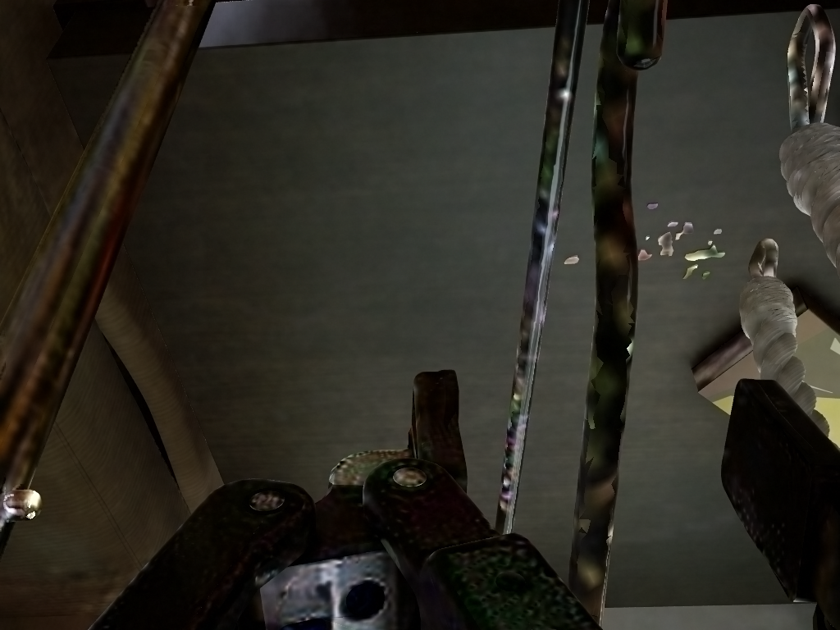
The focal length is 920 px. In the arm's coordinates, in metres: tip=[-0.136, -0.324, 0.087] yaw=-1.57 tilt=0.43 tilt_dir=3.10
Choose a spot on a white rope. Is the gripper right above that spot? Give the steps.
White rope: pixel (819, 201)
Spot straight below the gripper: (547, 118)
Gap right in the picture ≈ 0.065 m
Gap up in the picture ≈ -0.003 m
Picture right, in the arm's axes = (cos(yaw), sin(yaw)) = (cos(-1.57), sin(-1.57)) = (0.001, -1.000)
Picture up, in the arm's axes = (-sin(yaw), cos(yaw)) = (1.000, 0.001)
Move = gap right × picture right + gap up × picture up = 0.065 × (0.001, -1.000) + (-0.003) × (1.000, 0.001) = (-0.003, -0.065) m
New position = tip + move = (-0.136, -0.324) + (-0.003, -0.065) = (-0.139, -0.389) m
Distance to move = √((-0.003)² + (-0.065)²) = 0.065 m
Lined up (within 0.02 m)? 0.065 ≥ 0.02, so no
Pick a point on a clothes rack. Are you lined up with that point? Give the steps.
Clothes rack: pixel (101, 187)
Spot straight below the gripper: (547, 118)
Gap right in the picture ≈ -0.144 m
Gap up in the picture ≈ -0.067 m
Picture right, in the arm's axes = (cos(yaw), sin(yaw)) = (cos(-1.57), sin(-1.57)) = (0.001, -1.000)
Picture up, in the arm's axes = (-sin(yaw), cos(yaw)) = (1.000, 0.001)
Move = gap right × picture right + gap up × picture up = -0.144 × (0.001, -1.000) + (-0.067) × (1.000, 0.001) = (-0.067, 0.144) m
New position = tip + move = (-0.136, -0.324) + (-0.067, 0.144) = (-0.203, -0.180) m
Distance to move = √((-0.067)² + 0.144²) = 0.159 m
Lined up (within 0.02 m)? 0.159 ≥ 0.02, so no
